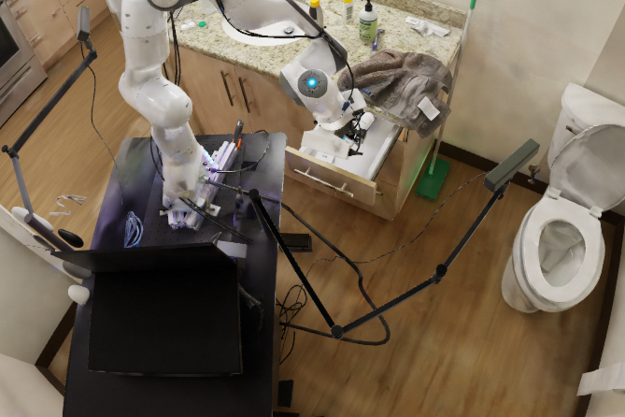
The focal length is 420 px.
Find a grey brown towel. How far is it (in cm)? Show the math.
Pixel: (393, 73)
Edges: (370, 57), (450, 112)
Size in pixels = √((450 − 370)² + (112 − 57)²) = 97 px
Real size ≈ 31.2 cm
Depth = focal length × real size / size in pixels = 420 × 31.2 / 97 = 135.1 cm
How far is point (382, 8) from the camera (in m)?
1.623
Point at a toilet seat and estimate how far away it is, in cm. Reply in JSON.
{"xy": [593, 250], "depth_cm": 147.4}
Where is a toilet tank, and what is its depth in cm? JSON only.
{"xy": [581, 111], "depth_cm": 138.4}
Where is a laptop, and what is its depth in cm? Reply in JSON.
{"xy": [177, 315], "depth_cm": 88.3}
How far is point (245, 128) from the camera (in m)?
1.868
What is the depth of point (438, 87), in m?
1.298
